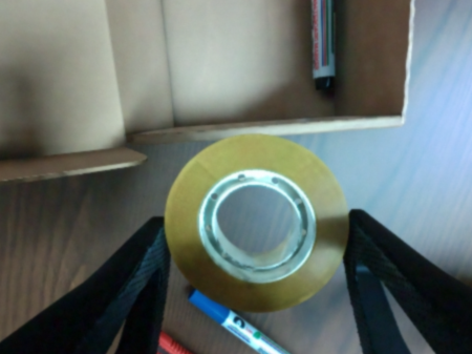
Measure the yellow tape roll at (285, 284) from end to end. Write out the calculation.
Physical span ≈ 5.5 cm
Endpoints: (164, 223), (349, 223)
Apparent span = 349 - 164 = 185 px
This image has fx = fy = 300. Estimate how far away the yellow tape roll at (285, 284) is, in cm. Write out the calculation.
Depth = focal length * physical span / apparent span = 300 * 5.5 / 185 = 8.9 cm
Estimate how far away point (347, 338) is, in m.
0.288
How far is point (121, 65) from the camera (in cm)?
14.9
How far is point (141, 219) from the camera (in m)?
0.265
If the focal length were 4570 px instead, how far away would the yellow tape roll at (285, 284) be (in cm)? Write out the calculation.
Depth = focal length * physical span / apparent span = 4570 * 5.5 / 185 = 135.9 cm
